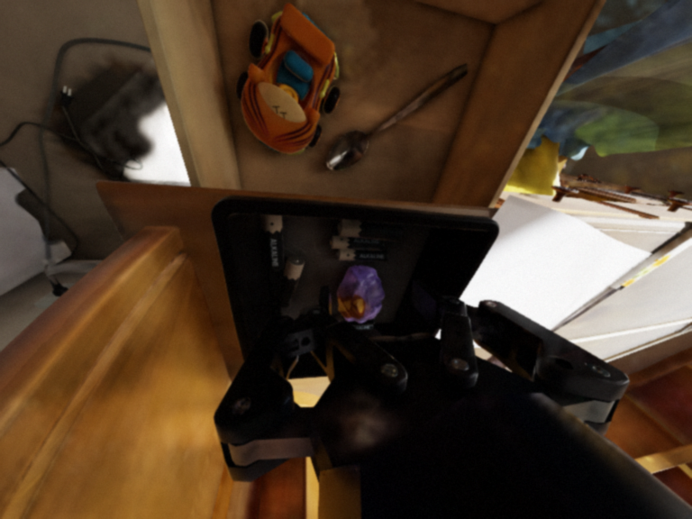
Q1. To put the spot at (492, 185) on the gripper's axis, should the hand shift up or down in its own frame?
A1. It's up.

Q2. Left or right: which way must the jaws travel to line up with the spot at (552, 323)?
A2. Right, that's it.

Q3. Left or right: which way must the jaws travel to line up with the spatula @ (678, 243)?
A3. Right, that's it.

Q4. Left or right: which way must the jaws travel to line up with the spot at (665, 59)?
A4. Right, that's it.

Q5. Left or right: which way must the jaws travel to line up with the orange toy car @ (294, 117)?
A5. Left, that's it.

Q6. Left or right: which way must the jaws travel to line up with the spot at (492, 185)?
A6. Right, that's it.

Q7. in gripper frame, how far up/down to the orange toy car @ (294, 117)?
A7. The gripper should go 0.155 m up.

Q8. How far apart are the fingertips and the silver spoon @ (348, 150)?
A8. About 0.214 m straight-line.

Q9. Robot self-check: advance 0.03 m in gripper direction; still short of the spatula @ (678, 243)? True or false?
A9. True.

